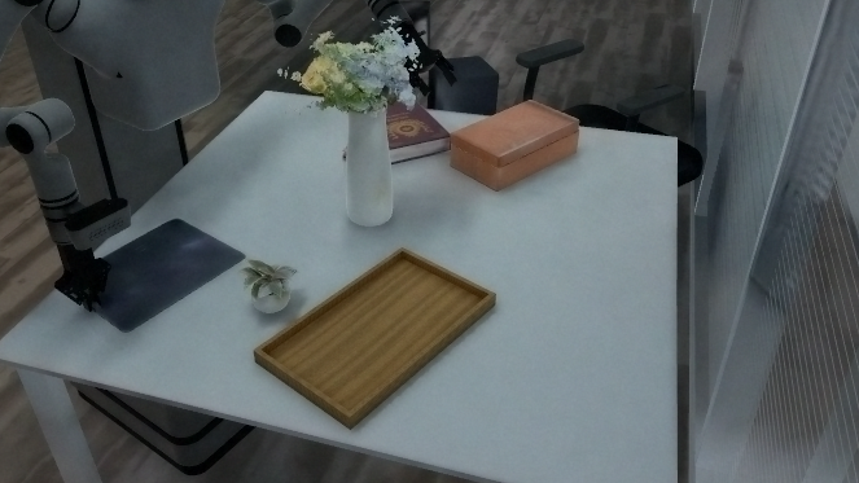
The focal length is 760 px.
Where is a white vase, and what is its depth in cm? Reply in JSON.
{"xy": [377, 205], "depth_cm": 141.4}
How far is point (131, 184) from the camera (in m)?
1.645
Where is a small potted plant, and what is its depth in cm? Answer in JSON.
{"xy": [272, 284], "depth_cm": 120.9}
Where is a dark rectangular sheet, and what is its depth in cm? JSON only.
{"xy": [178, 250], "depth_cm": 139.5}
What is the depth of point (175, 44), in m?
1.394
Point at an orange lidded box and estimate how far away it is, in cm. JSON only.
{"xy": [534, 136], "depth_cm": 155.6}
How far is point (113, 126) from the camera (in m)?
1.560
